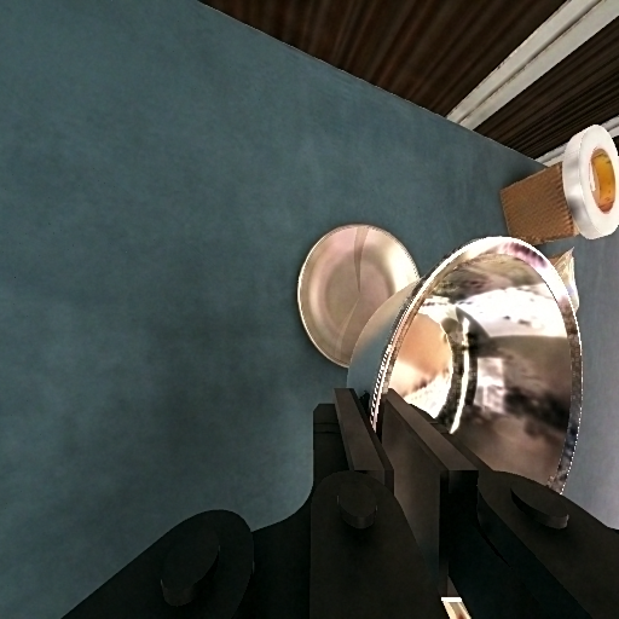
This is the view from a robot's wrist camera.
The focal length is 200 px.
Find the distance between the brown cardboard box near x=549, y=220 and the camera. (Unit: inches) Reply in plain English.
Along the camera's viewing axis, the brown cardboard box near x=549, y=220 is 9.7 inches out.
Find the distance between the surface at x=162, y=255 and the camera. (Unit: inches) Reply in plain English.
Along the camera's viewing axis, the surface at x=162, y=255 is 5.6 inches out.
Find the distance between the surface at x=298, y=70 and the camera. (Unit: inches) Reply in plain English.
Along the camera's viewing axis, the surface at x=298, y=70 is 7.1 inches out.
Find the distance between the white tape roll near x=601, y=149 and the camera. (Unit: inches) Reply in plain English.
Along the camera's viewing axis, the white tape roll near x=601, y=149 is 9.2 inches out.
